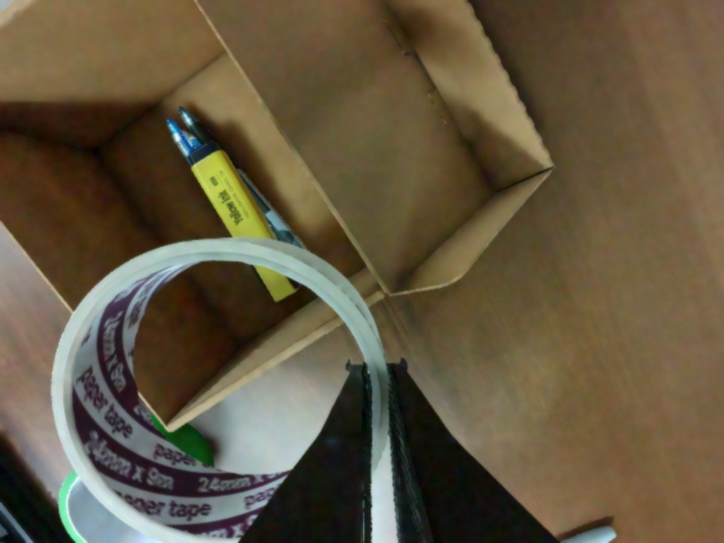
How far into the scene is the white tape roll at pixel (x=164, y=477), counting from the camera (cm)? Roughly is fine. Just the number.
10

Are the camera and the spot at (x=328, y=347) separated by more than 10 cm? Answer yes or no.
Yes.

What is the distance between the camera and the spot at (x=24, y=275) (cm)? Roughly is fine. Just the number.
26

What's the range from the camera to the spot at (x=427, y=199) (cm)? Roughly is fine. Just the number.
19

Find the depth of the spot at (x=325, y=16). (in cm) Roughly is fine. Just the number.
18

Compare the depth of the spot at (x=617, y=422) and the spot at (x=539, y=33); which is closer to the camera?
spot at (x=539, y=33)

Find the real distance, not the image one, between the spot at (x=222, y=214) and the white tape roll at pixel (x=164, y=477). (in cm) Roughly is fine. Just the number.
16

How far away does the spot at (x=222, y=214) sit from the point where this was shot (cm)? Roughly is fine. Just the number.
22

